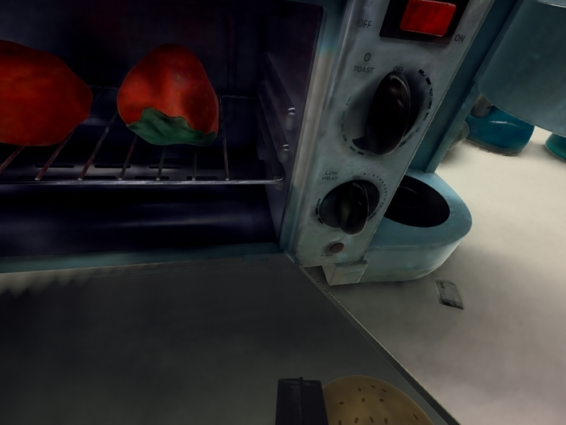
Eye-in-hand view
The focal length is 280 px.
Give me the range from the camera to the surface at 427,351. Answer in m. 0.197
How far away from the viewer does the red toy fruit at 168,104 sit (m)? 0.142
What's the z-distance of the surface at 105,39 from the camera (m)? 0.213
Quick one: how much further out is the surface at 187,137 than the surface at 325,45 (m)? 0.041
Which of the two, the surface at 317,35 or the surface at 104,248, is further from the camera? surface at 104,248
